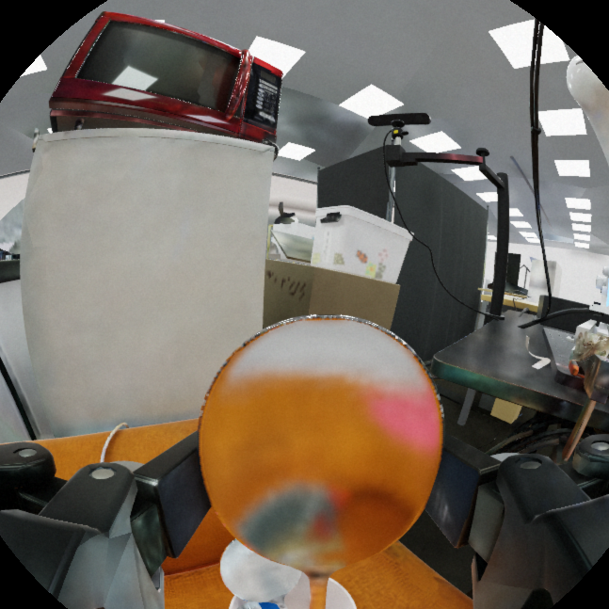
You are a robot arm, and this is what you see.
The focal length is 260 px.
greater camera distance (the surface at (x=178, y=384), the surface at (x=341, y=460)): the surface at (x=178, y=384)
the surface at (x=350, y=424) to the surface at (x=563, y=381) dist: 26.5 cm
distance camera to the surface at (x=253, y=241): 46.1 cm
depth reading for the surface at (x=350, y=424): 6.0 cm
measured distance the surface at (x=294, y=479) to the surface at (x=178, y=384): 43.7 cm
front-most of the surface at (x=563, y=381), the surface at (x=294, y=479): the surface at (x=294, y=479)
